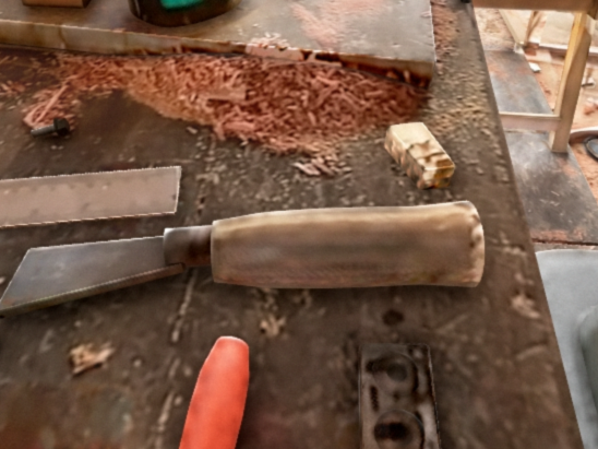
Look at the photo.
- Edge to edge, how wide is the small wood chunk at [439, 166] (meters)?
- Roughly 0.026 m.
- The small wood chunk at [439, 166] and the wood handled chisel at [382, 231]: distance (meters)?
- Roughly 0.082 m.
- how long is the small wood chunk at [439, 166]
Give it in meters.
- Roughly 0.048 m.
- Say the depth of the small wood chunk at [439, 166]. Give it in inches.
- Roughly 12.3 in.
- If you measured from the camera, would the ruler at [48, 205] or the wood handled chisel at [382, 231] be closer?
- The wood handled chisel.
